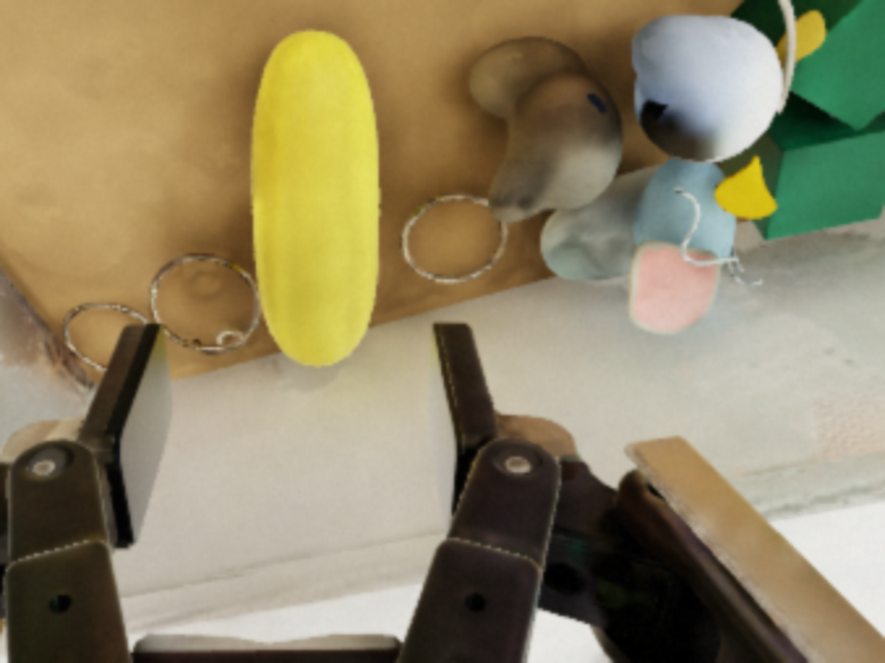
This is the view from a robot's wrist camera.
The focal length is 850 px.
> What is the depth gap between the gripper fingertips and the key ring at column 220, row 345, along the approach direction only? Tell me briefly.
Estimated 8.1 centimeters.
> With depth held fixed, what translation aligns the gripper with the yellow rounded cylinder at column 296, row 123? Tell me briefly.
Approximately 0.2 centimeters to the left and 3.2 centimeters up.
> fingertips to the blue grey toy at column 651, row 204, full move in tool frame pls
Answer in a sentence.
It's 8.2 centimeters to the right, 1.1 centimeters up and 4.6 centimeters forward in the gripper's frame.
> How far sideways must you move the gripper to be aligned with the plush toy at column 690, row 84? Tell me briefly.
7.7 centimeters to the right, approximately.
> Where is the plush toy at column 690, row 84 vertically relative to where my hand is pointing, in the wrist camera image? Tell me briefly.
Roughly 4.5 centimeters up.
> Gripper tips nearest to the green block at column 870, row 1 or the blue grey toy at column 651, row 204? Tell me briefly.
Nearer: the blue grey toy
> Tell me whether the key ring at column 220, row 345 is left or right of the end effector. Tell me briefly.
For the key ring at column 220, row 345, it's left.
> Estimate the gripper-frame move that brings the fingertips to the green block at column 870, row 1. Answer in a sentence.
Move the gripper 11.7 centimeters to the right, 5.8 centimeters up and 4.2 centimeters forward.
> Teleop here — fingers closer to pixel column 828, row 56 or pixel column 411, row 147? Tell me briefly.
Pretty sure it's pixel column 411, row 147.
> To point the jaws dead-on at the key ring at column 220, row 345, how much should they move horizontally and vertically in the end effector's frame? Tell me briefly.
It's 2.8 centimeters to the left and 4.9 centimeters down.
